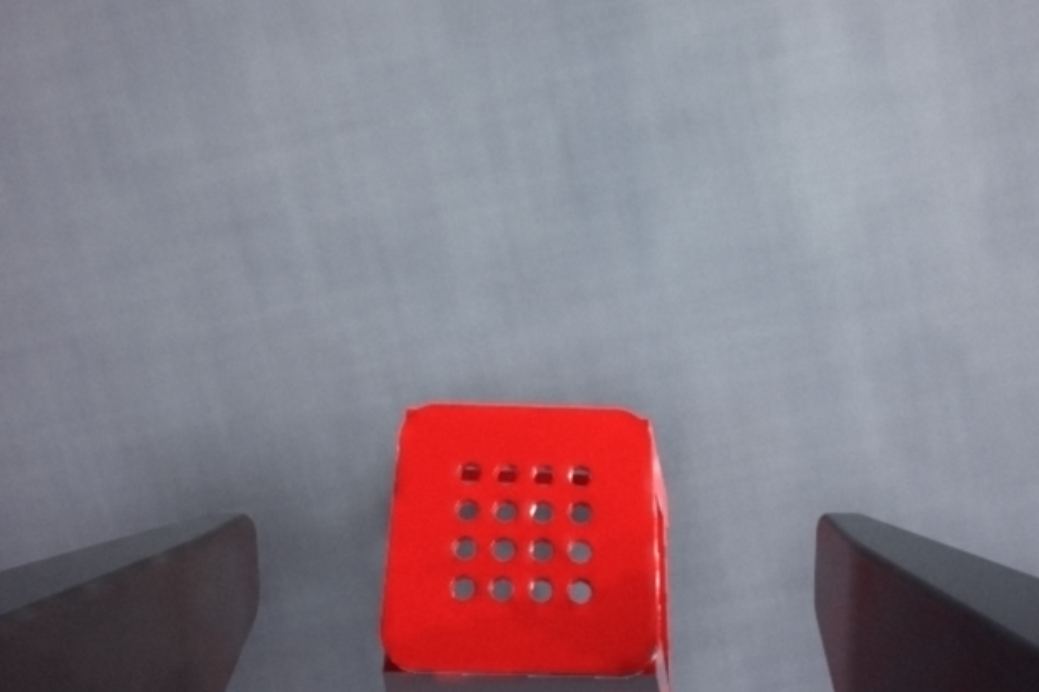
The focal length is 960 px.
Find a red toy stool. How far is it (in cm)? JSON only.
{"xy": [453, 662], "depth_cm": 8.3}
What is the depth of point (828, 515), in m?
0.09
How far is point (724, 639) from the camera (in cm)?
13.6
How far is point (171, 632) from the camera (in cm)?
7.8
